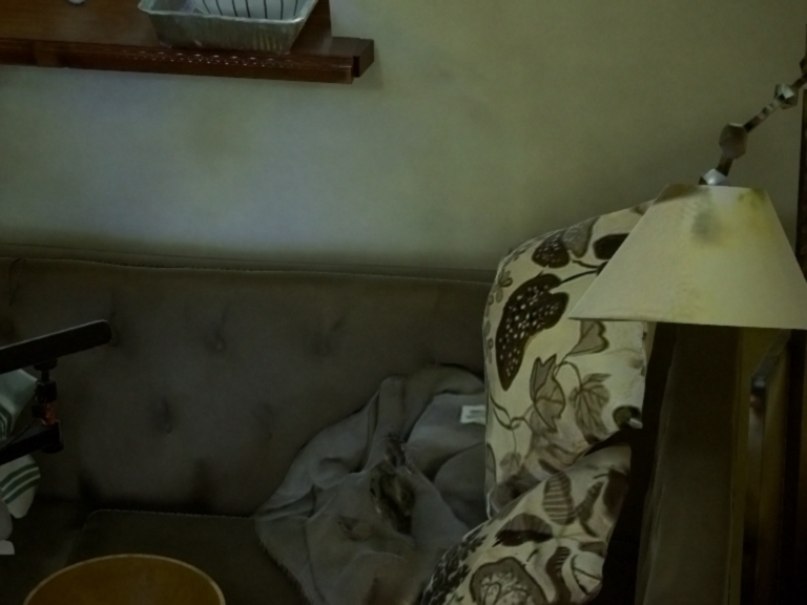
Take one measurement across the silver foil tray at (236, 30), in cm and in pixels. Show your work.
Real span: about 21.3 cm
Opposite edges: (153, 27), (302, 27)
Span in pixels = 302 - 153 = 149 px
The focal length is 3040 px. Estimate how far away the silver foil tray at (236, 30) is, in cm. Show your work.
Depth = focal length * real span / span in pixels = 3040 * 21.3 / 149 = 434.6 cm
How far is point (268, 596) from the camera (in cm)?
431.3
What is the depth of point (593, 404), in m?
3.97
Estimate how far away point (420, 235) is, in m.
4.54
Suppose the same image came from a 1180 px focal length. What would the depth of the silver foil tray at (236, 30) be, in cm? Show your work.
Depth = focal length * real span / span in pixels = 1180 * 21.3 / 149 = 168.7 cm
